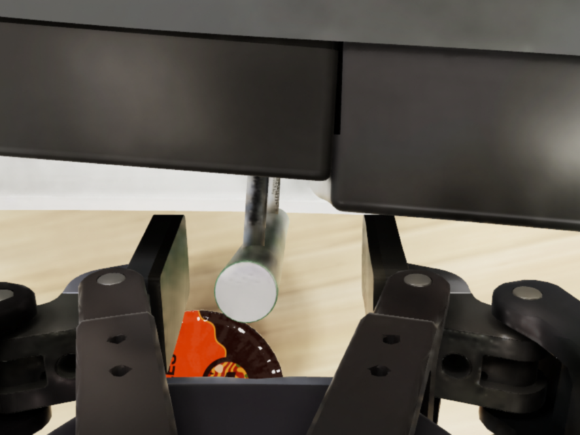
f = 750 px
Q1. Need to know the nearer one: the spot at pixel (449, 403) or the spot at pixel (292, 176).
A1. the spot at pixel (292, 176)

Q2. Estimate the true distance between the spot at pixel (308, 317) and the spot at pixel (449, 403). Give it in mm.
A2. 156 millimetres

Q3. Need the closer of the spot at pixel (92, 22) and the spot at pixel (228, 352) to the camera.
A3. the spot at pixel (92, 22)

